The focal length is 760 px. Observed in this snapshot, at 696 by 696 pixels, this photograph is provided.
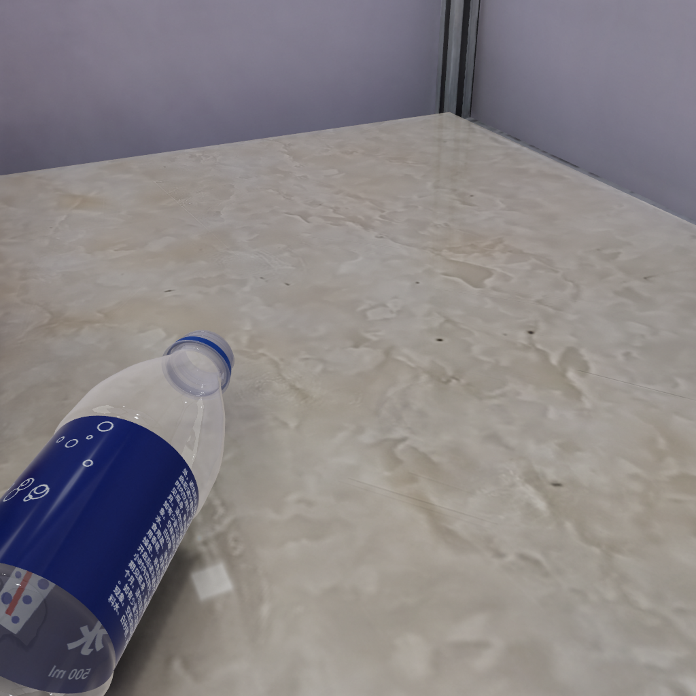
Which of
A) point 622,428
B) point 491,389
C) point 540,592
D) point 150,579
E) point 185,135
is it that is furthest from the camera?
point 185,135

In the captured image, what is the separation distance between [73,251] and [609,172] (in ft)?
1.505

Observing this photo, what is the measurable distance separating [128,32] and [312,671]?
613 millimetres

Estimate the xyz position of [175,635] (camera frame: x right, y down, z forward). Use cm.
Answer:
(-5.9, 9.8, 25.8)

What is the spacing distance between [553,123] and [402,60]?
0.612 ft

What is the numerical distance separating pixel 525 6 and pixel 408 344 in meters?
0.470

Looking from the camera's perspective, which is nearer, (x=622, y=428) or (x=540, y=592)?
(x=540, y=592)

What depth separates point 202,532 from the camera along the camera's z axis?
0.977 feet

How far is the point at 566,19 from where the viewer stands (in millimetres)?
680

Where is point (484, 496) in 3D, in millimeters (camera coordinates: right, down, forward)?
(56, 62, 314)

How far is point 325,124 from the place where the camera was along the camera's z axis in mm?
808

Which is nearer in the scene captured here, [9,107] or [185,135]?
[9,107]

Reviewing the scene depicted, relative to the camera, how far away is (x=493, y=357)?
40.3 centimetres

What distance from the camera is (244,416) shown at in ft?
1.182

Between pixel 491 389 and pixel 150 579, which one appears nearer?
pixel 150 579

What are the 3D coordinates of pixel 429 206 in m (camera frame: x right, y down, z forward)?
(0.062, -0.109, 0.583)

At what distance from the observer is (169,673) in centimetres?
24.6

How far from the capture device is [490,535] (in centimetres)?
29.6

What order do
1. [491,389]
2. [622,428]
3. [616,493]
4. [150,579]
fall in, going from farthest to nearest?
[491,389], [622,428], [616,493], [150,579]

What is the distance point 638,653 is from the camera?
0.251 meters

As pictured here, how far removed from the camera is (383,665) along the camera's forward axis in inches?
9.76

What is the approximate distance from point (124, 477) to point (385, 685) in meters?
0.107

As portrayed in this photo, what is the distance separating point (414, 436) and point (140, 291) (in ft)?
0.695
